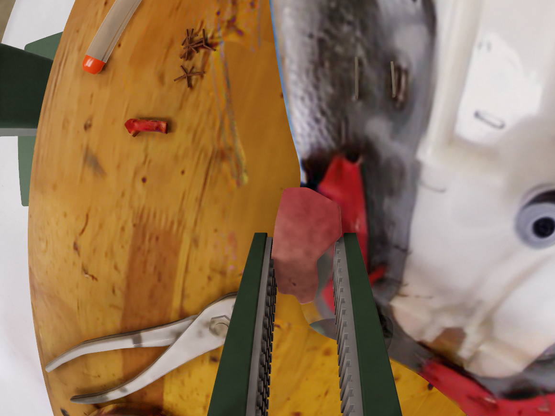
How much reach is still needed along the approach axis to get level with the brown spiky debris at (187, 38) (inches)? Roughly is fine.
Something like 3 in.
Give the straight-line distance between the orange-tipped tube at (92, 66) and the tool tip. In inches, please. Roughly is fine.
The gap is 6 in.
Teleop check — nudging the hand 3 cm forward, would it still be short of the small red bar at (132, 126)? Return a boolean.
True
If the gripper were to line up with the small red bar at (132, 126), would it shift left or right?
Easy: left.
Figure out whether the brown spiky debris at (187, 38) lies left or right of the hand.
Left.
